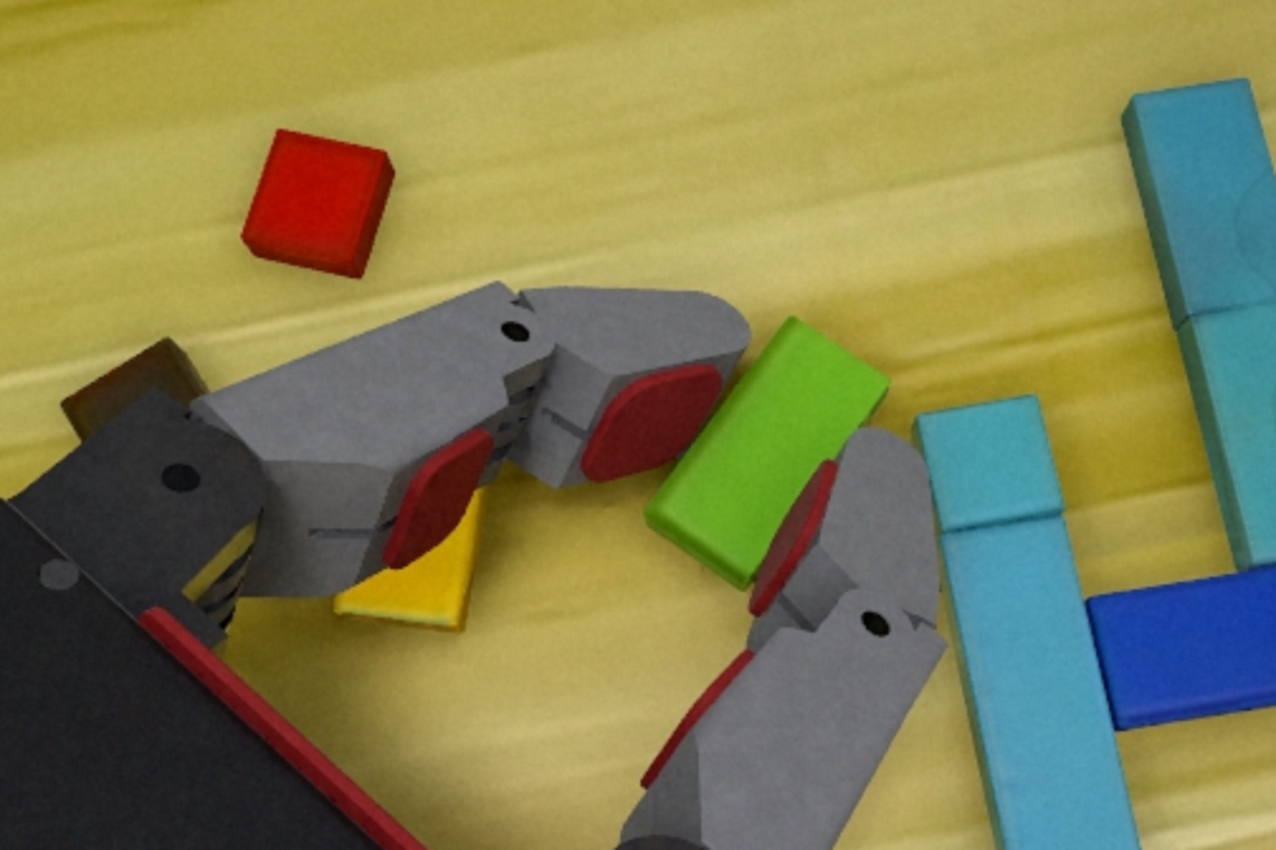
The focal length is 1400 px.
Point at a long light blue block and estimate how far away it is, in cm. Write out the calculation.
Location: (1026, 734)
Endpoints: (972, 739), (1108, 710)
Size in pixels = sqrt((1108 - 972)^2 + (739 - 710)^2) = 139 px
True size: about 3.0 cm
Depth = focal length * true size / size in pixels = 1400 * 3.0 / 139 = 30.2 cm
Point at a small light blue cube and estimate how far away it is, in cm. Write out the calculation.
Location: (991, 466)
Endpoints: (974, 404), (997, 523)
Size in pixels = sqrt((997 - 974)^2 + (523 - 404)^2) = 121 px
True size: about 2.8 cm
Depth = focal length * true size / size in pixels = 1400 * 2.8 / 121 = 32.4 cm
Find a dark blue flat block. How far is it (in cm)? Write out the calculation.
Location: (1170, 676)
Endpoints: (1223, 574), (1245, 710)
Size in pixels = sqrt((1245 - 1223)^2 + (710 - 574)^2) = 138 px
True size: about 3.0 cm
Depth = focal length * true size / size in pixels = 1400 * 3.0 / 138 = 30.4 cm
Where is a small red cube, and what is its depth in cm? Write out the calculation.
Location: (335, 190)
Endpoints: (298, 266), (338, 141)
Size in pixels = sqrt((338 - 298)^2 + (266 - 141)^2) = 131 px
True size: about 3.2 cm
Depth = focal length * true size / size in pixels = 1400 * 3.2 / 131 = 34.2 cm
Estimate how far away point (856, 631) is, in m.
0.252
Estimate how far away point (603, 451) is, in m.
0.292
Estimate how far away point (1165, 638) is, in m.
0.307
